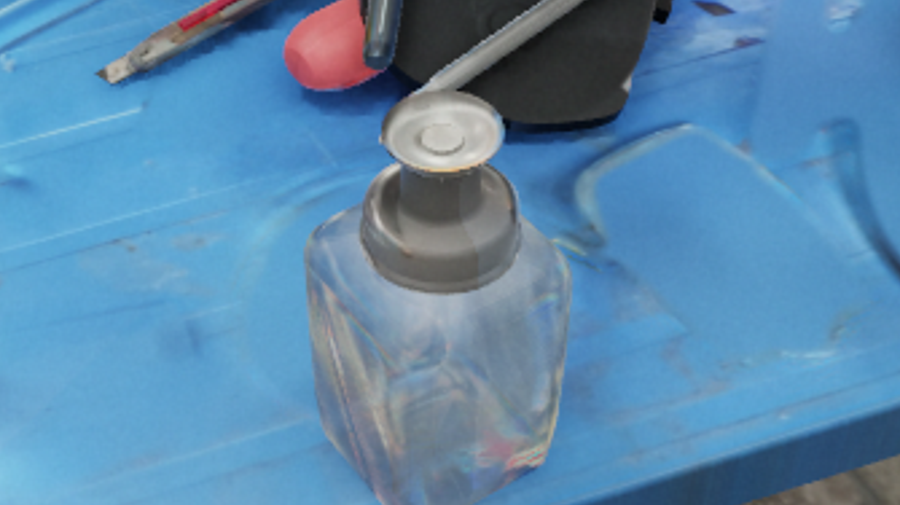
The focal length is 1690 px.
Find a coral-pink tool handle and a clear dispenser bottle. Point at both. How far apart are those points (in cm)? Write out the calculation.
Coral-pink tool handle: at (321, 47), depth ≈ 58.2 cm
Clear dispenser bottle: at (492, 388), depth ≈ 43.3 cm
Gap across the image ≈ 11.0 cm
Depth gap = 58.2 - 43.3 = 14.9 cm
Distance = √(gap across the image² + depth gap²) = √(11.0² + 14.9²) = 18.5 cm
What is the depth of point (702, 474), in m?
0.48
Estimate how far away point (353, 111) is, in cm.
59.2
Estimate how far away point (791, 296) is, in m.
0.52
